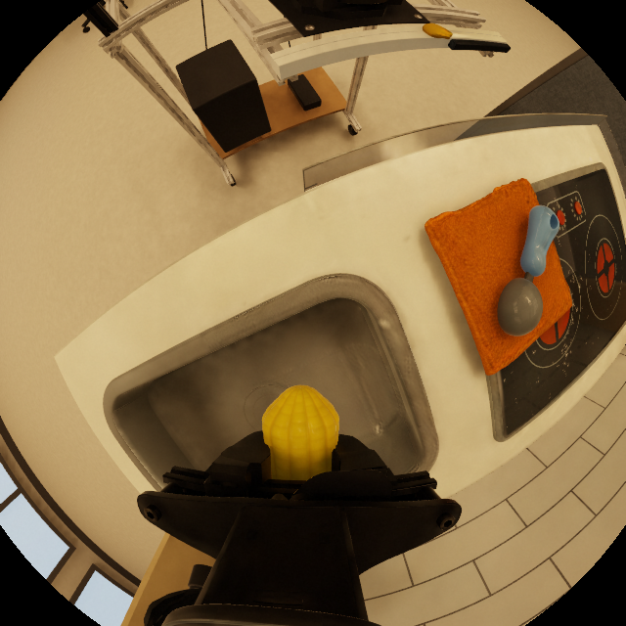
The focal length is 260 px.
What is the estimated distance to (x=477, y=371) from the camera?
154mm

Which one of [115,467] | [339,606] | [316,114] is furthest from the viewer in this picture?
[115,467]

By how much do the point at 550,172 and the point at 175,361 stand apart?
1.050 ft

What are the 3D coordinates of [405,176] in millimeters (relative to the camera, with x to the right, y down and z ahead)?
(55, -81, 134)

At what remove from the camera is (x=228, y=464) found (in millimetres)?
75

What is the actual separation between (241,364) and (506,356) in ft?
0.674

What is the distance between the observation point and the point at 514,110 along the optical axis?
30.4cm

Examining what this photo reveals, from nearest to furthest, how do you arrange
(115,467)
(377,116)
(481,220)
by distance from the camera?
(481,220)
(377,116)
(115,467)

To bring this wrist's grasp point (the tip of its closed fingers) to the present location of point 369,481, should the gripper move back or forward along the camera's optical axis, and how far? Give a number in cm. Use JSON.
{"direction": "back", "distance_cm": 5.4}

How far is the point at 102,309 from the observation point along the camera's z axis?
828 mm

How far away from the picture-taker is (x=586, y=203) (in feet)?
0.420

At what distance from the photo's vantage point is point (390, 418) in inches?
8.88

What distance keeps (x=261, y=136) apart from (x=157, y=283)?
726 mm

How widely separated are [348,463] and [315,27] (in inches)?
11.97

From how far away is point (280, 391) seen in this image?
0.221 meters

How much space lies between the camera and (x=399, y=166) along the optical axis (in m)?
0.133

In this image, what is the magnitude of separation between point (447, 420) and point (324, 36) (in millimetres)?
1336

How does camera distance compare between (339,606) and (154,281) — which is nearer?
(339,606)

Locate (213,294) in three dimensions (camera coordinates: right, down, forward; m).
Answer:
(-0.058, -0.011, 0.145)

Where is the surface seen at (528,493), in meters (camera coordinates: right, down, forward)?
(0.181, 0.152, 0.126)

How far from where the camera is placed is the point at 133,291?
144 millimetres

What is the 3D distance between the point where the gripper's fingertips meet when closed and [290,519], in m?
0.072

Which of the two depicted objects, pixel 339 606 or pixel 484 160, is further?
pixel 484 160

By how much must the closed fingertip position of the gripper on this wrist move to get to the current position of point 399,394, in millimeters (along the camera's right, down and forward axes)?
(82, 1, 95)

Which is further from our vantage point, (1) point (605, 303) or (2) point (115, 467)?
(2) point (115, 467)

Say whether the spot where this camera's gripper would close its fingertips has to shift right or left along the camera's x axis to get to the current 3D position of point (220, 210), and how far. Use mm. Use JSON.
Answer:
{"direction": "left", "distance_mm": 301}

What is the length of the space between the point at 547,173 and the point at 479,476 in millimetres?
272
